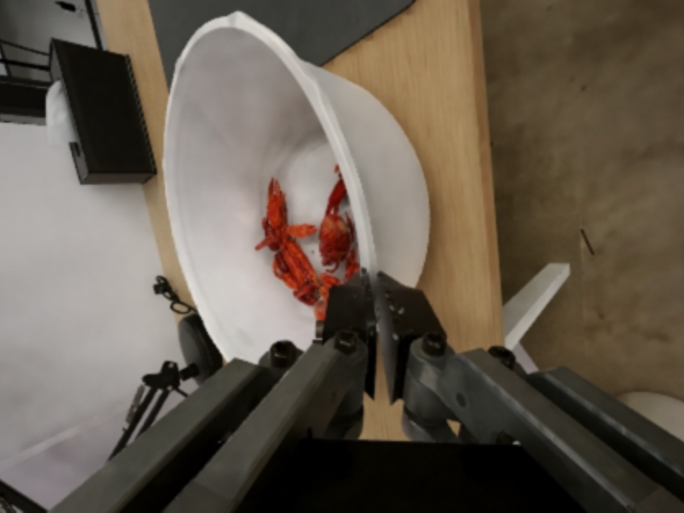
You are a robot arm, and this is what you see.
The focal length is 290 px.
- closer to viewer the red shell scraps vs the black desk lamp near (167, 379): The red shell scraps.
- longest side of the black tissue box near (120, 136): 8.6 in.
